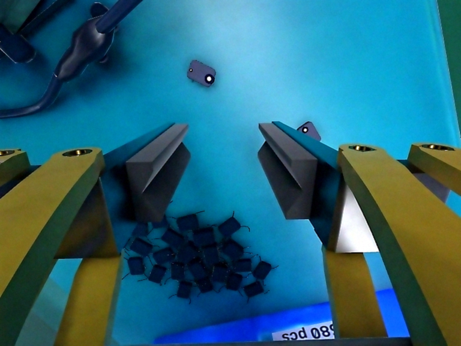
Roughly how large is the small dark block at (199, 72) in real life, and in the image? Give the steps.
Physical span ≈ 2.0 cm
Edges: (189, 67), (214, 80)
Span in pixels = sqrt((214 - 189)^2 + (80 - 67)^2) = 28 px
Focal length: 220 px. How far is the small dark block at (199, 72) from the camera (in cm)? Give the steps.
Distance = focal length * physical span / span in pixels = 220 * 2.0 / 28 = 15.7 cm
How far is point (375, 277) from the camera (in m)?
0.228
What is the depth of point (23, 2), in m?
0.132
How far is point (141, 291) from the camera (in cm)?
22.5
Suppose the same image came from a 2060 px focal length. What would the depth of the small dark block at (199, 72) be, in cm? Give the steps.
Distance = focal length * physical span / span in pixels = 2060 * 2.0 / 28 = 147.1 cm
